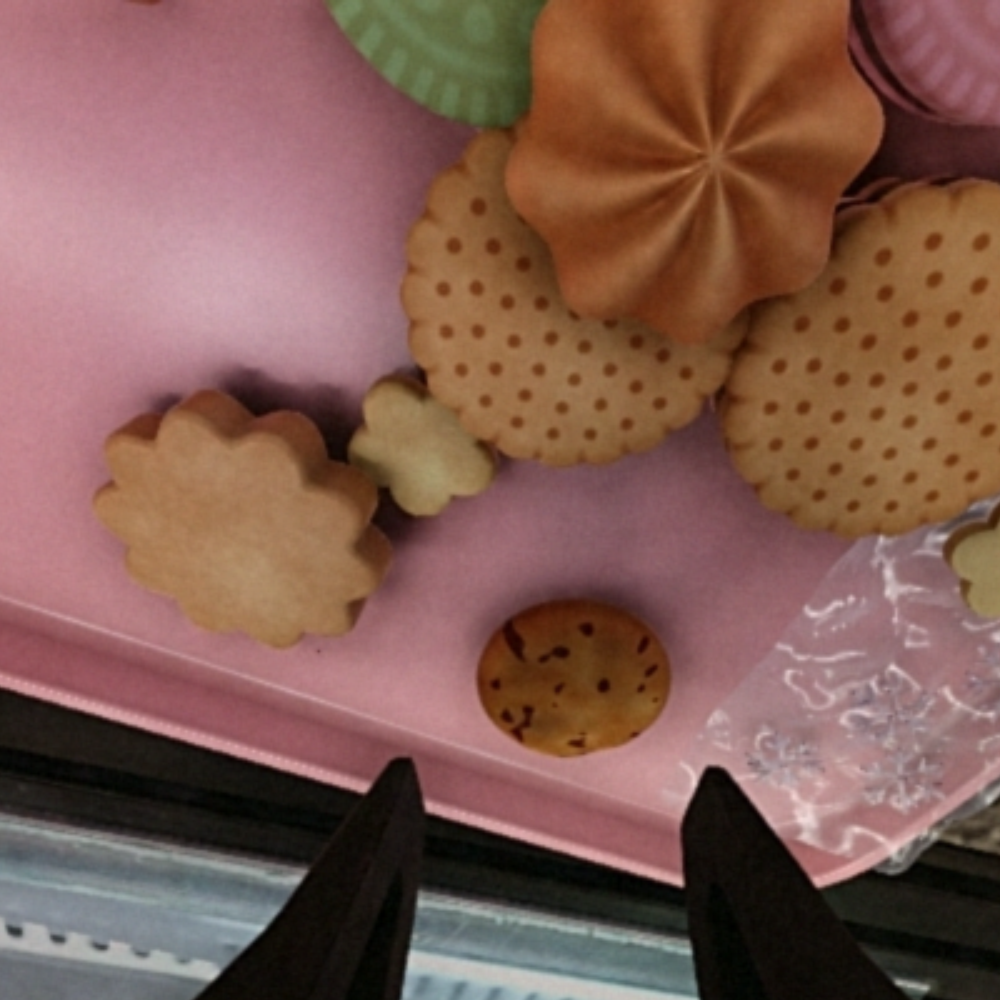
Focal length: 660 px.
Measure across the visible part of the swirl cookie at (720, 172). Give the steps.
Physical size ≈ 3.5 cm
Edges: (505, 172), (859, 172)
Size in the image = 859 - 505 = 354 px
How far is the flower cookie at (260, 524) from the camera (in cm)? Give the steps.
Physical size ≈ 4.1 cm
Edges: (107, 481), (392, 561)
Size in the image = √((392 - 107)² + (561 - 481)²) = 296 px
Distance = focal length · physical size / size in the image = 660 · 4.1 / 296 = 9.1 cm
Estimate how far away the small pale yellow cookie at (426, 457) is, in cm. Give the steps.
Physical size ≈ 2.0 cm
Edges: (362, 403), (470, 494)
Size in the image = √((470 - 362)² + (494 - 403)²) = 141 px
Distance = focal length · physical size / size in the image = 660 · 2.0 / 141 = 9.4 cm
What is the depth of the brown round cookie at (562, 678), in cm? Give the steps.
Physical size ≈ 3.5 cm
Edges: (477, 696), (667, 656)
Size in the image = √((667 - 477)² + (696 - 656)²) = 194 px
Distance = focal length · physical size / size in the image = 660 · 3.5 / 194 = 11.9 cm
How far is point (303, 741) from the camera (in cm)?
12.6
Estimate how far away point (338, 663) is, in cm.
12.4
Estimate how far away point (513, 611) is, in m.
0.117
